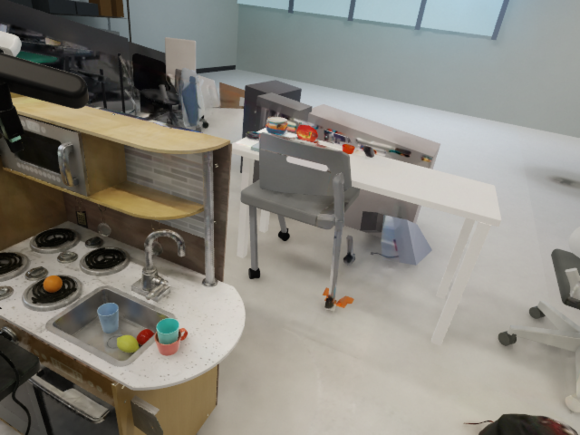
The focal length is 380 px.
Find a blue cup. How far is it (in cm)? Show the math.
Location: (106, 321)
Endpoints: (107, 302), (107, 333)
Size in the image = 333 - 302 = 31 px
Real size ≈ 7.7 cm
Distance = focal length * real size / size in the image = 380 * 7.7 / 31 = 94.4 cm
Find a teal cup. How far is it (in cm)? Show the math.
Location: (169, 336)
Endpoints: (167, 318), (167, 344)
Size in the image = 344 - 318 = 26 px
Real size ≈ 5.7 cm
Distance = focal length * real size / size in the image = 380 * 5.7 / 26 = 83.3 cm
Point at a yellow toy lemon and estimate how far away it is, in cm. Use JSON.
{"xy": [125, 341], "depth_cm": 92.1}
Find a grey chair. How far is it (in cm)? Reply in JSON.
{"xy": [286, 163], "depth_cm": 167.0}
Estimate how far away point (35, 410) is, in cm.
105.0
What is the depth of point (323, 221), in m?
1.621
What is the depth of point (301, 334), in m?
1.726
